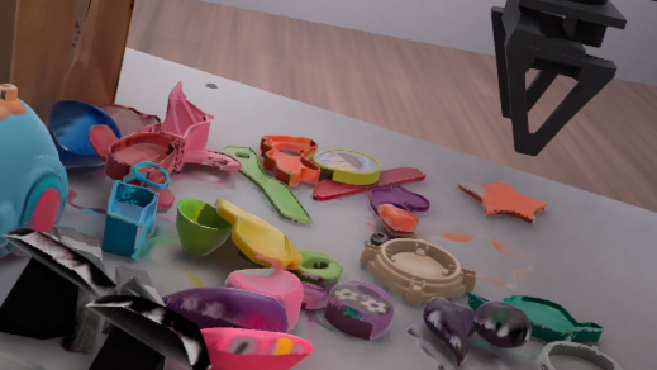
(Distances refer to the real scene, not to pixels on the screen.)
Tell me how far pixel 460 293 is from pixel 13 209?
24.1 cm

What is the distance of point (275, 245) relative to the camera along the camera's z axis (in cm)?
48.7

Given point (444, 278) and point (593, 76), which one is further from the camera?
point (593, 76)

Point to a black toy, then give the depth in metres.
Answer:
(55,287), 0.401 metres

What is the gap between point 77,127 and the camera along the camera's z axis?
58.2cm

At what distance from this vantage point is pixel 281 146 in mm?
660

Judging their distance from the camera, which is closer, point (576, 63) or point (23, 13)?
point (23, 13)

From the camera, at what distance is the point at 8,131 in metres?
0.43

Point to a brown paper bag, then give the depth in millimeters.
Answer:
(115,29), 633 millimeters

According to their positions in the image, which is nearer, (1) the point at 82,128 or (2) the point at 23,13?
(2) the point at 23,13

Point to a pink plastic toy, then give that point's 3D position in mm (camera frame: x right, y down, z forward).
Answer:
(189,145), at (-90, -26, 608)

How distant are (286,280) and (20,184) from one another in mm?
133

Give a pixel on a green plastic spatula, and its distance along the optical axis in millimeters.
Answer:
[272, 188], 597 millimeters

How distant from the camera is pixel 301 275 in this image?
1.616 feet

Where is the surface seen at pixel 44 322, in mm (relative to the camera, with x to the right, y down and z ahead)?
(-122, 59, 404)

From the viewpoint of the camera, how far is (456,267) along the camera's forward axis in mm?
530

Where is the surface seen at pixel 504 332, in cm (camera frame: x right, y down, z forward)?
(8.5, 7.1, 46.4)

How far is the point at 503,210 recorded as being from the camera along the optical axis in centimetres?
64.2

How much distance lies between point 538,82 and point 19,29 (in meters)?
0.36

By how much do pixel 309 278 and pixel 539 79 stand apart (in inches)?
11.01

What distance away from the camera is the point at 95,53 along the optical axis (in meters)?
0.62
